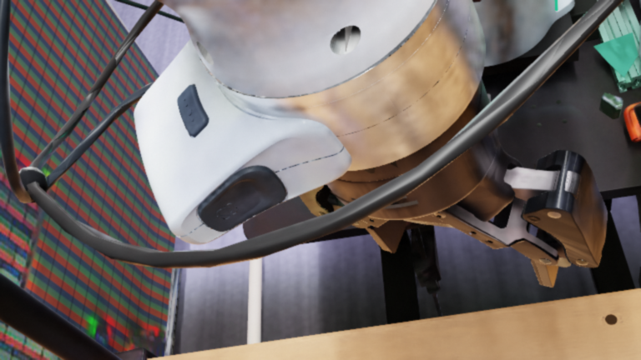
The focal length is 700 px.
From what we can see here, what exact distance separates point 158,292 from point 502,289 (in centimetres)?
75.1

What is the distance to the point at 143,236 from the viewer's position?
153.6 centimetres

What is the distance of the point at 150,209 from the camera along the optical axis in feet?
5.23

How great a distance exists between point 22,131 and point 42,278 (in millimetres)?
255

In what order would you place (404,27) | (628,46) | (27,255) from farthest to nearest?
1. (27,255)
2. (628,46)
3. (404,27)

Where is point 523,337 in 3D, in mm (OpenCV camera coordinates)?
(169, 131, 583)

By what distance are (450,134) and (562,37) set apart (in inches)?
3.03

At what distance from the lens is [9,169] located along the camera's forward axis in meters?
0.23

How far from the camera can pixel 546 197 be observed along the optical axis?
0.28 meters

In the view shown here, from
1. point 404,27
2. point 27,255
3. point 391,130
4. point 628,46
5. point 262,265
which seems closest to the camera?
point 404,27

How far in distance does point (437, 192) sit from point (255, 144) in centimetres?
8.3

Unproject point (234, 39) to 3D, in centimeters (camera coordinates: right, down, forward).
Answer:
(-2.4, -3.8, 19.1)

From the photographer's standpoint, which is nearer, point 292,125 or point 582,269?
point 292,125

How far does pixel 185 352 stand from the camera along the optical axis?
1.65 meters

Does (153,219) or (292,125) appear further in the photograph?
(153,219)

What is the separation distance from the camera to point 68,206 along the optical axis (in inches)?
50.72

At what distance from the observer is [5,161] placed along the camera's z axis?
23.1 cm

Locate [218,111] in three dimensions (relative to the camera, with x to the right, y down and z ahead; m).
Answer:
(-0.034, -0.023, 0.234)

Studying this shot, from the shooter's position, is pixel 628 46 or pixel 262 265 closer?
pixel 628 46

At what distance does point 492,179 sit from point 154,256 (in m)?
0.14

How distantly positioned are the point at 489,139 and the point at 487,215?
0.158 ft

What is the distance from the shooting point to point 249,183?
232mm

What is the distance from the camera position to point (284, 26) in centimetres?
18.3
